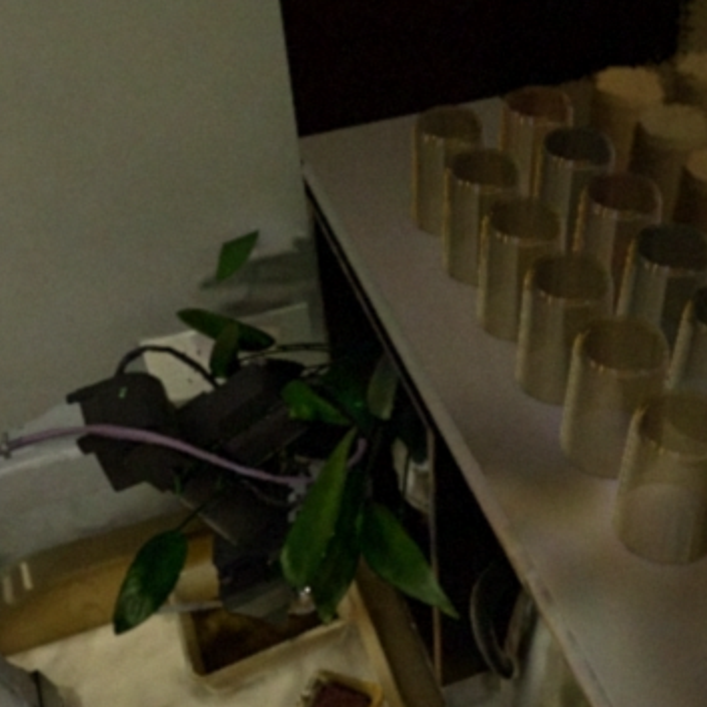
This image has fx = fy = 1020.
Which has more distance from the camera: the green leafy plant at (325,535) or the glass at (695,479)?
The green leafy plant.
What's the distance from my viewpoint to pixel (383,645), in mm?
1046 millimeters.
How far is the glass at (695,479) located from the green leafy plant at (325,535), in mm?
287 millimeters.
